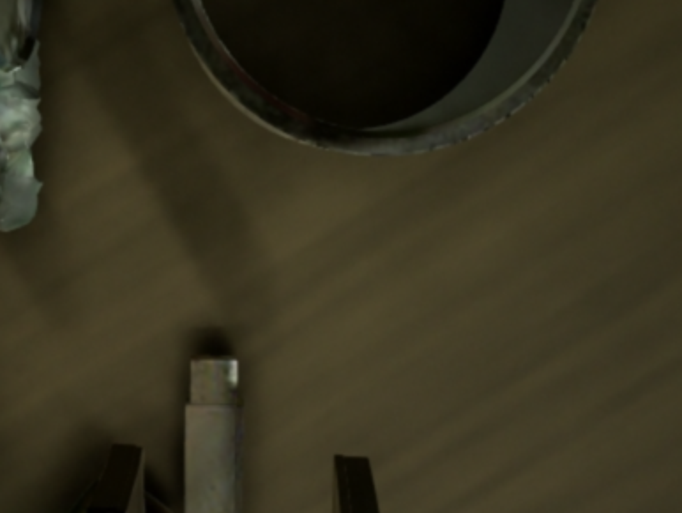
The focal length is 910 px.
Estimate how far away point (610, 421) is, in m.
0.236
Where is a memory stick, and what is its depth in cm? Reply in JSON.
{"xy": [209, 503], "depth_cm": 23.0}
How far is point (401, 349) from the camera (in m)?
0.233
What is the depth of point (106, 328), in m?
0.231
